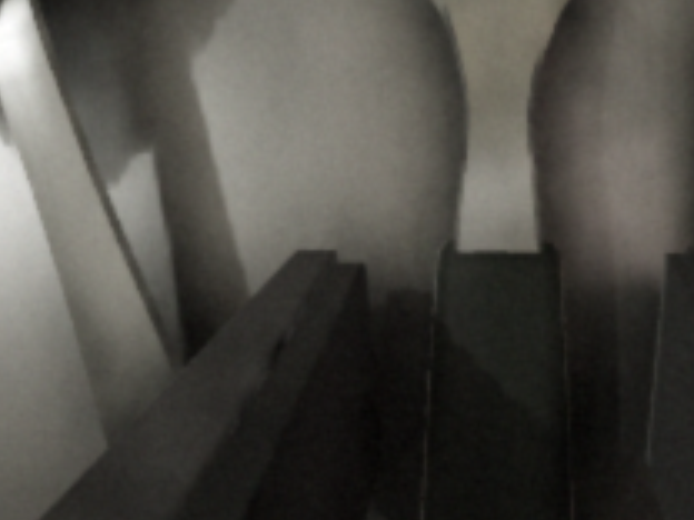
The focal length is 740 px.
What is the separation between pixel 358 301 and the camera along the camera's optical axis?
7.0 centimetres

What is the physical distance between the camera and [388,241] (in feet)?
0.278

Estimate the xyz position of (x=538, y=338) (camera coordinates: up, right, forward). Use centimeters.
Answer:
(-0.8, 1.9, 7.1)

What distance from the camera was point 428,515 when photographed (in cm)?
7.3

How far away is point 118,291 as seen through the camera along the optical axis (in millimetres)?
79

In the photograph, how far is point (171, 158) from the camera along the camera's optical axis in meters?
0.090

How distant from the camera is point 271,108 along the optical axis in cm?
8.9

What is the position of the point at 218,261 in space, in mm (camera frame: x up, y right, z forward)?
(-1, -13, 88)

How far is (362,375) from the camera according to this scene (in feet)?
0.232

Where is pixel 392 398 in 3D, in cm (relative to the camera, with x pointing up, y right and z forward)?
(-1.6, 0.6, 8.3)

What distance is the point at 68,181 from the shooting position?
0.260 ft

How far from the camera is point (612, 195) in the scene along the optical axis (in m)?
0.080
